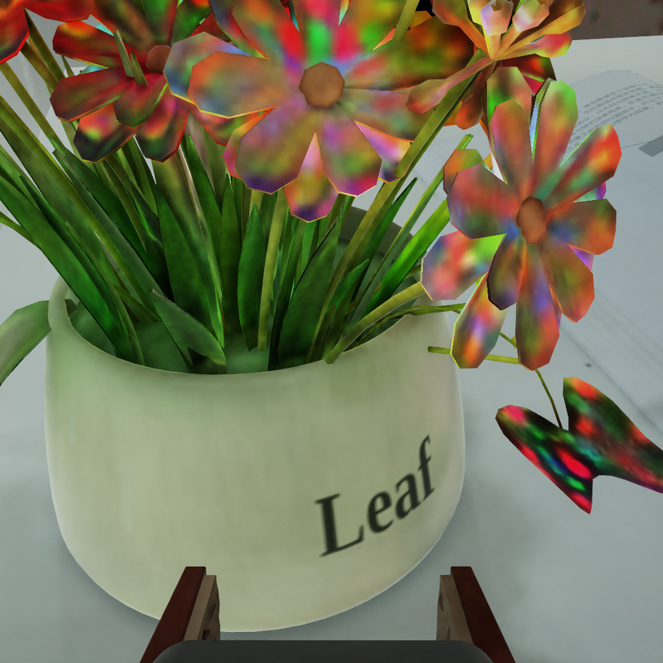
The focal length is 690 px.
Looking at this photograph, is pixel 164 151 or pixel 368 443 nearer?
pixel 164 151

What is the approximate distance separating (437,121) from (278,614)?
13.0cm

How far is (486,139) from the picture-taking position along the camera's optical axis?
0.416 metres

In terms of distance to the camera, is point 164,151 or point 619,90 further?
point 619,90

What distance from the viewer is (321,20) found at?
0.316ft

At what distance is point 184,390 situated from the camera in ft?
0.476

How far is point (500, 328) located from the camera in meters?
0.088

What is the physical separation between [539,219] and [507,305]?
0.014 metres

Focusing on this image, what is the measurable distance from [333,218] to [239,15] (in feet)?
0.144

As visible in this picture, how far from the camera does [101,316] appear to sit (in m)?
0.154

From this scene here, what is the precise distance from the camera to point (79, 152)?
11.5 centimetres

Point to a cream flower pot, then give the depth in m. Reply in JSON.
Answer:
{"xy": [309, 340], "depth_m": 0.147}

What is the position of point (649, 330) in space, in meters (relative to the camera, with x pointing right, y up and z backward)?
(0.123, 0.000, -0.267)

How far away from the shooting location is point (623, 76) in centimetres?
41.5

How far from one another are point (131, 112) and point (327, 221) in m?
0.059

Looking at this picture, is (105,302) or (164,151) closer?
(164,151)

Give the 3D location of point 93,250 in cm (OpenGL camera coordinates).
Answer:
(-5.8, 2.0, -16.8)

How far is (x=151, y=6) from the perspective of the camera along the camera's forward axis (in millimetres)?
120
